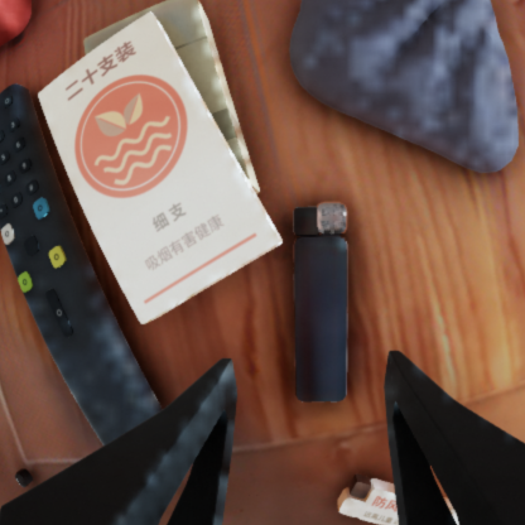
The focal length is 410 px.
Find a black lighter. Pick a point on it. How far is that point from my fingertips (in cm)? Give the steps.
Where the fingertips would meet: at (309, 372), depth ≈ 11.2 cm
Black lighter: at (313, 364), depth ≈ 15.5 cm
Ahead = object depth - fingertip depth = 15.5 - 11.2 = 4.3 cm
Right of the fingertips ≈ 0.1 cm
Down from the fingertips ≈ 0.9 cm
Total distance = √(ahead² + right² + down²) = √(4.3² + 0.1² + 0.9²) = 4.4 cm
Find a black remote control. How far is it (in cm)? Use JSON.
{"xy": [59, 251], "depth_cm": 14.7}
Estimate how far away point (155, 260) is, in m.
0.126
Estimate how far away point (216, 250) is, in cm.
12.6
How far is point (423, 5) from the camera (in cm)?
13.4
